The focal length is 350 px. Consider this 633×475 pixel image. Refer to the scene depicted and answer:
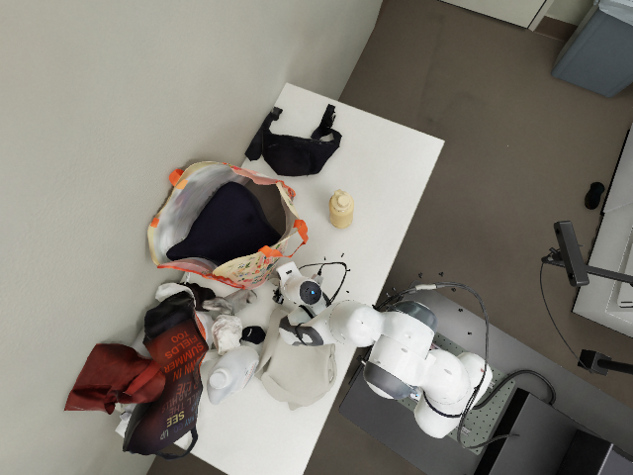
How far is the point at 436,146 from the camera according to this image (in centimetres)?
147.1

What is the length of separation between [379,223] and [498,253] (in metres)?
1.273

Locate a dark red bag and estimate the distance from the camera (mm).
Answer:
[98,389], 1081 mm

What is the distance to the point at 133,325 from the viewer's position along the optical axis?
1.238 metres

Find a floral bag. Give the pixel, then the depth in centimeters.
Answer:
(243, 269), 118.0 centimeters

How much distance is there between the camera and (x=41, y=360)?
89.9 centimetres

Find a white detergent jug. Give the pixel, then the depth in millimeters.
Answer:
(243, 360), 1156 millimeters

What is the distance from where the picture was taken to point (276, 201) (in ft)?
4.803

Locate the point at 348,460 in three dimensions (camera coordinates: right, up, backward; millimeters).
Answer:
(191, -1328, -2075)

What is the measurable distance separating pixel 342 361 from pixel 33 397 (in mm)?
940

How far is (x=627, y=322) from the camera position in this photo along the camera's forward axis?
1.837 metres

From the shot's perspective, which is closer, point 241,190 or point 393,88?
point 241,190

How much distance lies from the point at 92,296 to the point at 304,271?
71.6 cm

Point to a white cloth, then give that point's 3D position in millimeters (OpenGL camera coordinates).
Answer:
(161,290), at (-562, -192, -1265)

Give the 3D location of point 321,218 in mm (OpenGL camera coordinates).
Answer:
(22, 80, -1439)

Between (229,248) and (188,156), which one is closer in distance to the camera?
(188,156)

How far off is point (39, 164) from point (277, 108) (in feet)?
3.384

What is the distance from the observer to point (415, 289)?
2.593 feet

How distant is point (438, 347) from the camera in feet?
4.353

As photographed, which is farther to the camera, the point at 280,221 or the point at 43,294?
the point at 280,221

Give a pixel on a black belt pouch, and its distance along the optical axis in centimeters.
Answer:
[282, 149], 143.5 centimeters

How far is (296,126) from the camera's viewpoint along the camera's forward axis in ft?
5.033
